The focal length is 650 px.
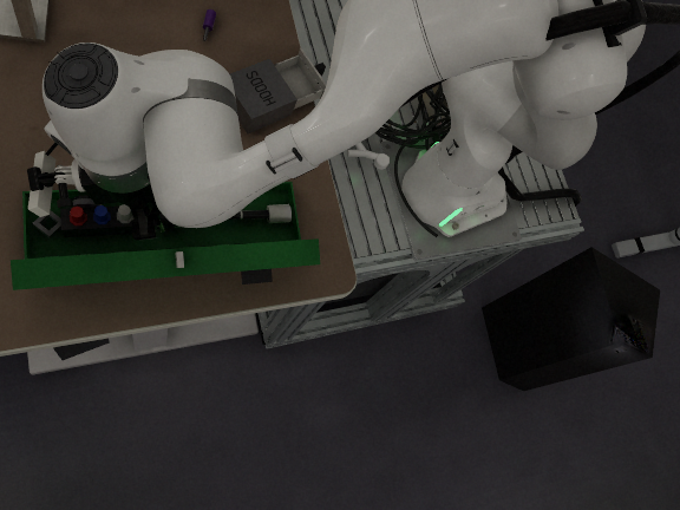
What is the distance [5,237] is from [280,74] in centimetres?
47.2

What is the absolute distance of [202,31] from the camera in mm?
1102

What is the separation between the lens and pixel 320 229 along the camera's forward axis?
1039 millimetres

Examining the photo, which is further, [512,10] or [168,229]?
[168,229]

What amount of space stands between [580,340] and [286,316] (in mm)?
745

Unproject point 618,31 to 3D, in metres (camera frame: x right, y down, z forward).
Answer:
(0.261, -0.210, 0.593)

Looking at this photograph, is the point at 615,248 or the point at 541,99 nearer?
the point at 541,99

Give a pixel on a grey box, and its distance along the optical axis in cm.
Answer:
(276, 83), 104.9 cm

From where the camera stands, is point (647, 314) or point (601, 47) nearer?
point (601, 47)

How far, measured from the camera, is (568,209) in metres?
1.373

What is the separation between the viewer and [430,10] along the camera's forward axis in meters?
0.557

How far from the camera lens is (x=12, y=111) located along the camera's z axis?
97.4 centimetres

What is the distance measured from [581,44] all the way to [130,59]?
16.77 inches

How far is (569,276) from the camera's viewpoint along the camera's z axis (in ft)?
5.348

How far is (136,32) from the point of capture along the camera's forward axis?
3.507 feet

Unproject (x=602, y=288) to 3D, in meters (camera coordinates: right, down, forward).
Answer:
(0.629, 0.081, 1.513)

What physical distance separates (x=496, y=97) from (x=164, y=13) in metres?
0.571

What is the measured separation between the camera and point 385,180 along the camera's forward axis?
1.278 meters
